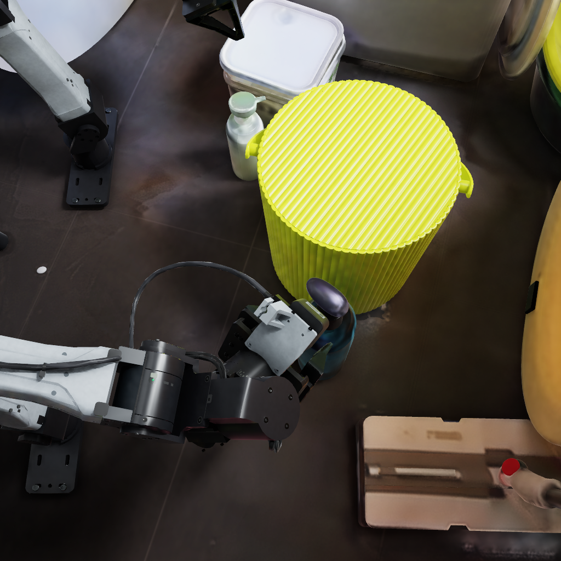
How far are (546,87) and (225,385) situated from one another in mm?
772

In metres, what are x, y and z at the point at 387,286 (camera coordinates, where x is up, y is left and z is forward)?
(-0.008, -0.151, 0.855)

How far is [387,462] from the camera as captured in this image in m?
0.835

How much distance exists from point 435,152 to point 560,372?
0.346 meters

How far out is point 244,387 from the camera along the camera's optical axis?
20.48 inches

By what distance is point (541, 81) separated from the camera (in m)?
1.013

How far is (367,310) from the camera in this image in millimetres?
948

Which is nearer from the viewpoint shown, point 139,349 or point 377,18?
point 139,349

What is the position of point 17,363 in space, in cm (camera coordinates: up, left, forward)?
(-6.9, 21.9, 50.5)

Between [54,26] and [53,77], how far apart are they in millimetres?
292

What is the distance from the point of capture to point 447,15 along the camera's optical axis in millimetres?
992

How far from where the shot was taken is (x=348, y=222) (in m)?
0.725

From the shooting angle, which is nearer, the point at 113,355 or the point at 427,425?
the point at 113,355

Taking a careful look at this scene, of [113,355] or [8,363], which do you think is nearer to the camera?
[8,363]

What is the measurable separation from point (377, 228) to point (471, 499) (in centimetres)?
39.9

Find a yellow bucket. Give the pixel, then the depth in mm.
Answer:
(377, 276), 796 mm

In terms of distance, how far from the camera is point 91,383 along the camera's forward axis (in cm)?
52.2

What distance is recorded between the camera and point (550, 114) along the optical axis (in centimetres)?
102.1
